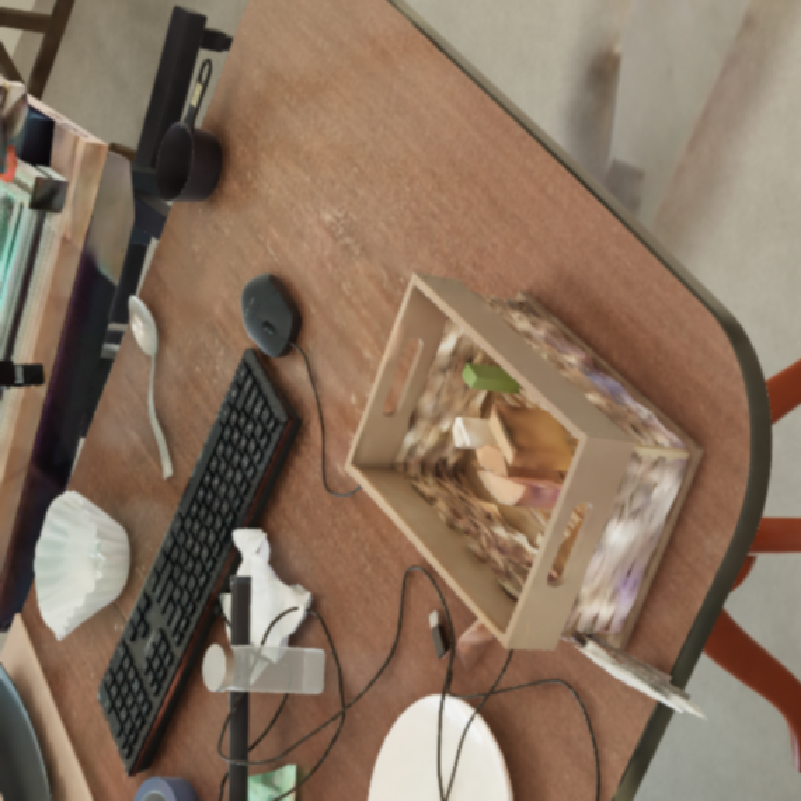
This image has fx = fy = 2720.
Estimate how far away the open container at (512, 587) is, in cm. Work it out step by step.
True span ≈ 22.4 cm
Edge pixels: (464, 603), (647, 399)
Span in pixels = √((647 − 464)² + (603 − 399)²) = 274 px
Depth = focal length × true span / span in pixels = 2720 × 22.4 / 274 = 222.4 cm
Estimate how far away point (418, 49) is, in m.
2.58
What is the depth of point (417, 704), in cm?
240.6
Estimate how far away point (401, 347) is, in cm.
234.4
